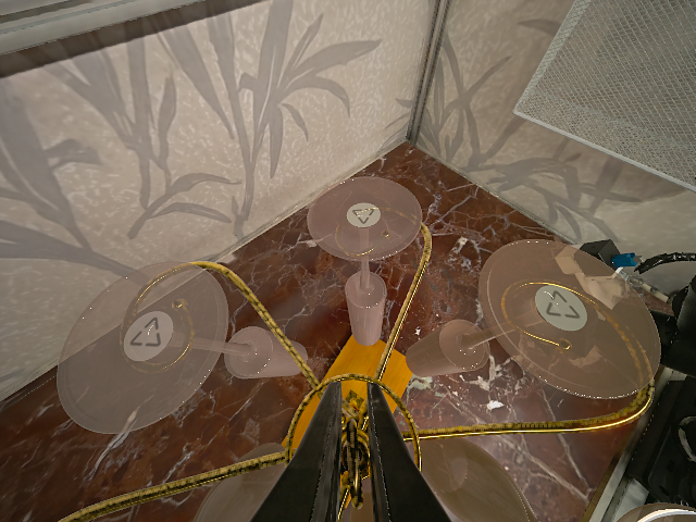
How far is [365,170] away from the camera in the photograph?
642 millimetres

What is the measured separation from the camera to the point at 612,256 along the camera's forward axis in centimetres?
26.0

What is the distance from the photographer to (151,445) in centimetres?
36.1

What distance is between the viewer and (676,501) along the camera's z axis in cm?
28.9

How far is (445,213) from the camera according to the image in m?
0.560

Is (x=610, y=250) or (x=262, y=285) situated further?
(x=262, y=285)

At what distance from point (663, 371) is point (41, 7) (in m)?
0.909

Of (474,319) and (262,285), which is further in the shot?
(262,285)

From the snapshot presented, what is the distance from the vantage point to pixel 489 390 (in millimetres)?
381

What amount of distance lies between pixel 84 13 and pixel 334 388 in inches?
15.25

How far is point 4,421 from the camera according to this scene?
0.384 m

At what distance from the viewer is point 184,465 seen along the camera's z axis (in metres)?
0.348

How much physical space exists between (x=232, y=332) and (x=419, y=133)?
759mm

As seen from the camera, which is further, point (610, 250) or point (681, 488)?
point (681, 488)

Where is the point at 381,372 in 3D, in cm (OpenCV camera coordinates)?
(1.6, 5.4, 11.2)

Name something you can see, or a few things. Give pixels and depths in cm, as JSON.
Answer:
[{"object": "clear wine glass", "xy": [550, 336], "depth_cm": 9.7}, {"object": "white mesh basket", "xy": [537, 71], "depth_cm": 36.1}, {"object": "wine glass rack", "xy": [360, 367], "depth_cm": 38.4}]

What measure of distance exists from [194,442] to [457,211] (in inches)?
26.86

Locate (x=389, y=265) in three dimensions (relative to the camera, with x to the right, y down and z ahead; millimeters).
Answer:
(91, 11, 497)
